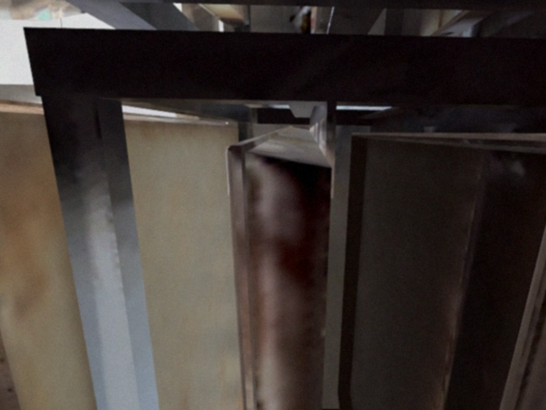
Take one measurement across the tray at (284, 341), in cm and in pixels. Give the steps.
Actual size ≈ 2.4 cm
Edge pixels: (237, 314), (326, 309)
Size in the image = sqrt((326 - 237)^2 + (314 - 309)^2) = 89 px
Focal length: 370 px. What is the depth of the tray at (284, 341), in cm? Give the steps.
Distance = focal length * actual size / size in the image = 370 * 2.4 / 89 = 10.0 cm
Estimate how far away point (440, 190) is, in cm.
24.2
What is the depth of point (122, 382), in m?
0.156
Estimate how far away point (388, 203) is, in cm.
38.7
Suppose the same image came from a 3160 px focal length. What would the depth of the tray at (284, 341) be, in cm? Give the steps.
Distance = focal length * actual size / size in the image = 3160 * 2.4 / 89 = 85.2 cm
